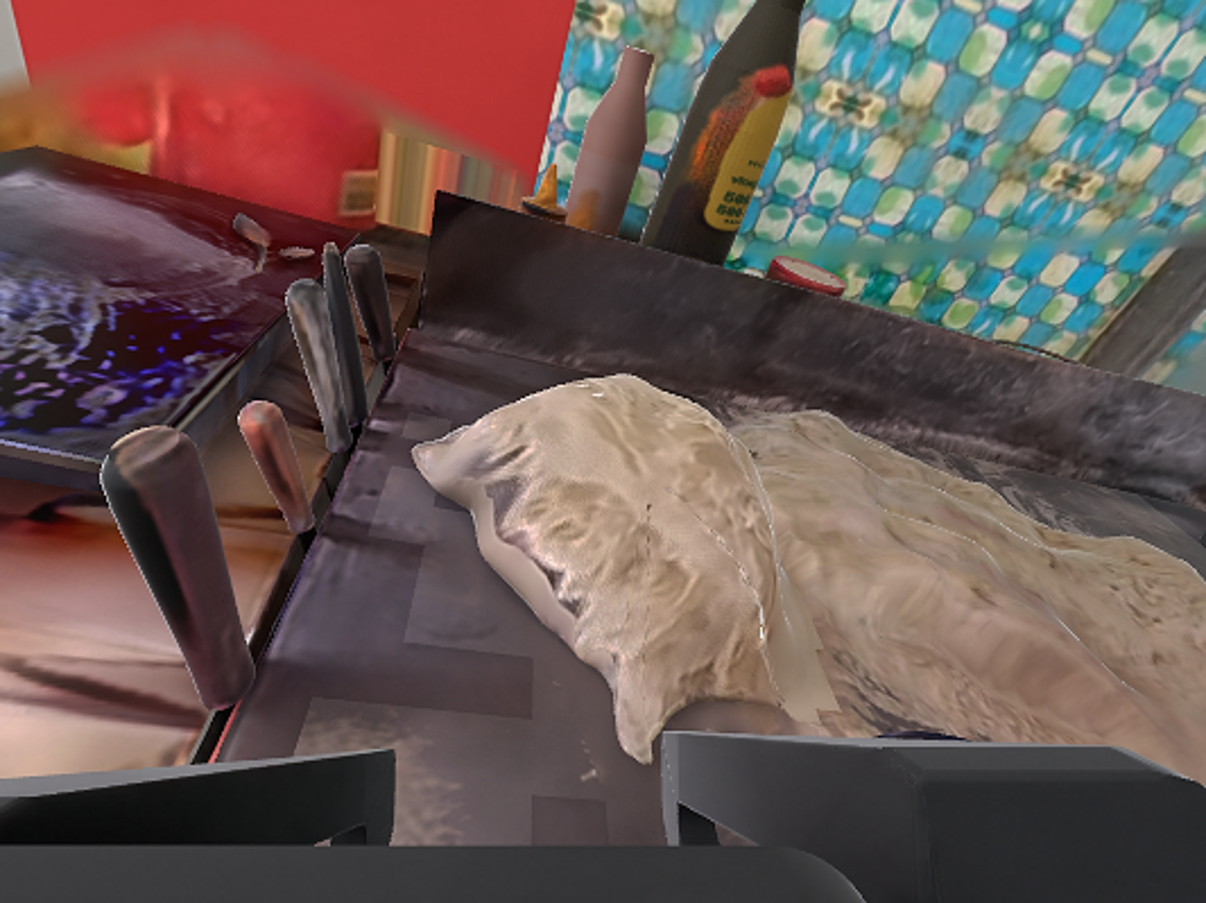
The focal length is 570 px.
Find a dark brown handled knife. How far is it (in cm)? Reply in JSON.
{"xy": [372, 299], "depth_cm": 42.9}
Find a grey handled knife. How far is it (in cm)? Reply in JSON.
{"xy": [311, 345], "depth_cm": 33.7}
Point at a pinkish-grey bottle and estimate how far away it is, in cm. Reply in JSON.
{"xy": [605, 207], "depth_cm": 55.5}
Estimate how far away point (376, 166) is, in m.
0.59
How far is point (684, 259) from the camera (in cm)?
49.6
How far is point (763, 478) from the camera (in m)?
0.44
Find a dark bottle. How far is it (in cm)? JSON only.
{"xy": [698, 164], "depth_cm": 46.1}
